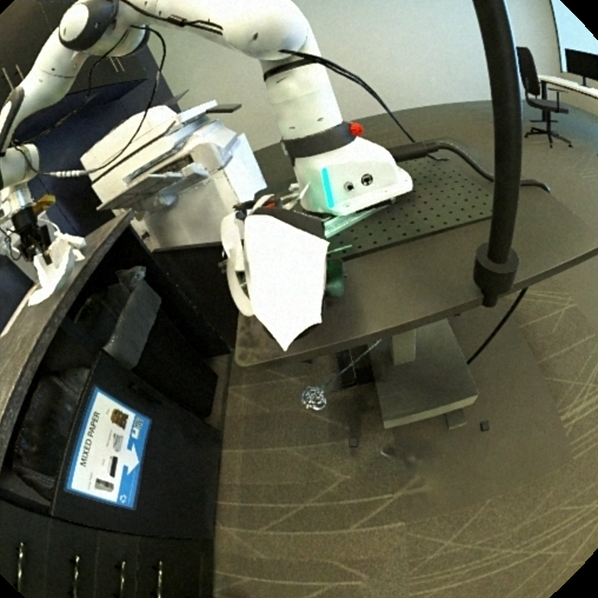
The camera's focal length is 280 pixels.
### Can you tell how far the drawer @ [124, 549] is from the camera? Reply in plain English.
15.7 inches, roughly.

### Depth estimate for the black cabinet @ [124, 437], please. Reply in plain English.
The black cabinet @ [124, 437] sits about 22.7 inches away.

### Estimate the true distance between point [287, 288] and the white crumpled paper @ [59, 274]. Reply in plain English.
25.4 inches

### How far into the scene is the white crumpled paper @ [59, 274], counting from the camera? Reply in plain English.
Depth: 19.8 inches.

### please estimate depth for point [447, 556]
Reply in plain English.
It's roughly 19.8 inches from the lens.

